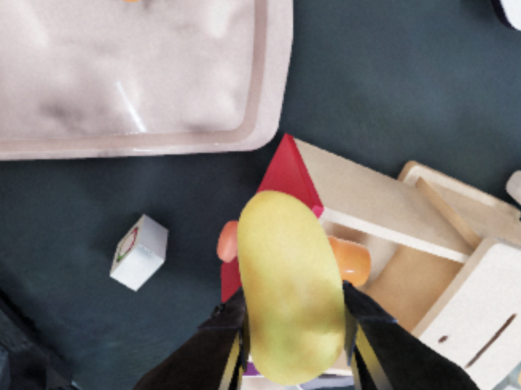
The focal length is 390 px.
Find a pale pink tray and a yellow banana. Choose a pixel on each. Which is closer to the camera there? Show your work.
Pale pink tray: at (214, 75), depth ≈ 23.0 cm
Yellow banana: at (287, 249), depth ≈ 10.5 cm
Depths: 10.5 < 23.0
Closer to the camera: yellow banana
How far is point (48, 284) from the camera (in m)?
0.280
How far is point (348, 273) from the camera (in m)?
0.256
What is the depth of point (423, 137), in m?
0.277
